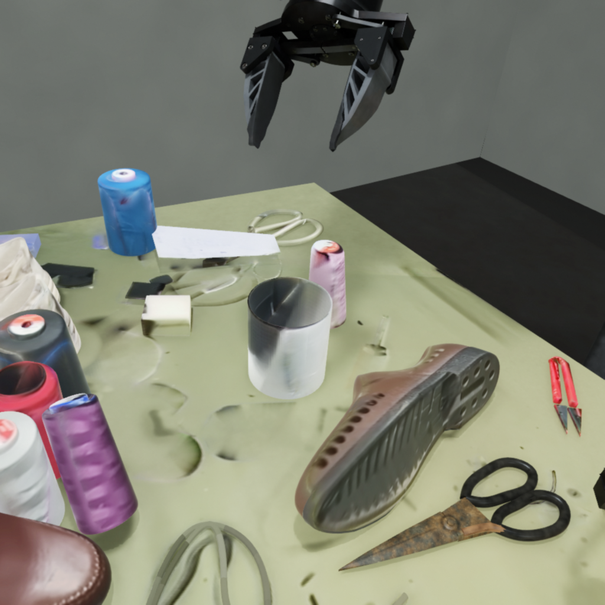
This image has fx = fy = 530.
Distance between the purple thread cone seen at x=89, y=447 and the brown shoe seen at x=419, y=394 please
Give it in centimeters. 26.8 cm
checking depth order, the shoelace seen at x=158, y=592 or the point at x=321, y=376 nearer the camera? the shoelace seen at x=158, y=592
What distance is there between the round open container seen at x=290, y=329 and the point at x=12, y=361 in centimeters? 23.9 cm
Compared with the point at x=301, y=302, is the point at x=36, y=241 closer to the camera? Return a boolean. false
Estimate the camera's range to the large scissors seen at x=452, y=521. Give it in centimeters. 44.0 cm
